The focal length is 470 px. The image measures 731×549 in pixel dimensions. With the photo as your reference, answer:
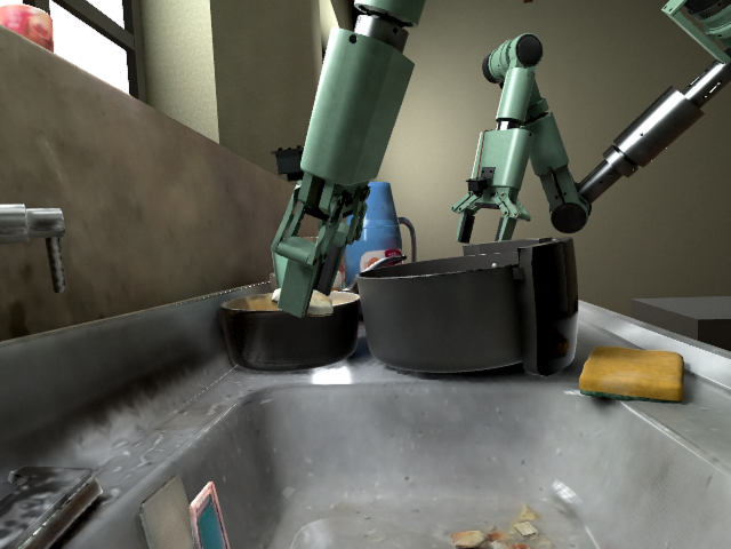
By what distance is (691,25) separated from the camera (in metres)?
0.714

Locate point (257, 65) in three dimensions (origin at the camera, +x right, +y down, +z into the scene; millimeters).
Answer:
(-233, -450, 1018)

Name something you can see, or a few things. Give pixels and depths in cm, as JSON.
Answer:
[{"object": "chrome tap valve", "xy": [22, 230], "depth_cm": 29.1}, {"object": "tap lever", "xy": [50, 246], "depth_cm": 30.9}, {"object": "air fryer pan", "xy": [463, 308], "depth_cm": 44.8}]

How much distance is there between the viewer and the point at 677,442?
0.309 meters

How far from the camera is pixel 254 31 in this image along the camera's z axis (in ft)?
3.298

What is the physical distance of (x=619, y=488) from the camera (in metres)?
0.360

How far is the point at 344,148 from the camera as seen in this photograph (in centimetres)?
31.4

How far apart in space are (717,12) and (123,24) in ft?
2.989

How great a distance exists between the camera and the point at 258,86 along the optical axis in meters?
1.019

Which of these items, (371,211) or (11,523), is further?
(371,211)

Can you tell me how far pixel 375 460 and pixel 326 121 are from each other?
1.016ft

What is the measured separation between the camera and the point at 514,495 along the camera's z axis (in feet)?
1.379

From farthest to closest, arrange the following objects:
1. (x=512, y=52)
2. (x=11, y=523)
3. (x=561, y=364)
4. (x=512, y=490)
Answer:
(x=512, y=52), (x=561, y=364), (x=512, y=490), (x=11, y=523)

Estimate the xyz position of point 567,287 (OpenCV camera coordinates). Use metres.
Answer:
(0.199, 0.013, 0.465)

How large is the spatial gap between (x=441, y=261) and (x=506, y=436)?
0.287 meters

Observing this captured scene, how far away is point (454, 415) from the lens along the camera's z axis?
447 millimetres

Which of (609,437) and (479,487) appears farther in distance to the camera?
(479,487)

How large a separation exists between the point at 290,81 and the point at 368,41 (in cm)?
111.2
